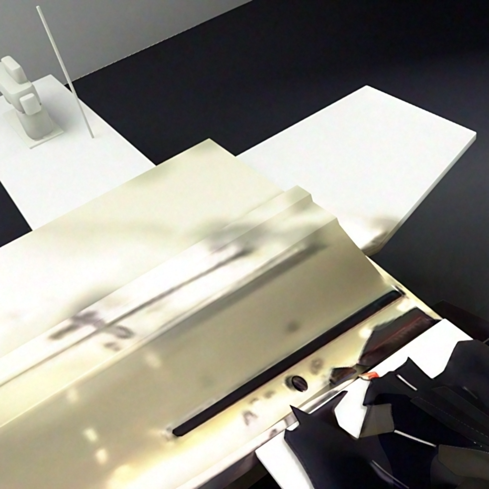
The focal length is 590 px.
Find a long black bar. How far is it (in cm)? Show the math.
Pixel: (255, 384)
Edges: (175, 435), (399, 292)
Size in pixels = sqrt((399 - 175)**2 + (435 - 292)**2) = 266 px
Physical size ~ 77.3 cm
Depth = focal length * physical size / size in pixels = 590 * 77.3 / 266 = 171.5 cm
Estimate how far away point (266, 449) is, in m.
1.422
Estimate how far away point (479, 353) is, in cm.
149.9
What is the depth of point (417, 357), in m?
1.531
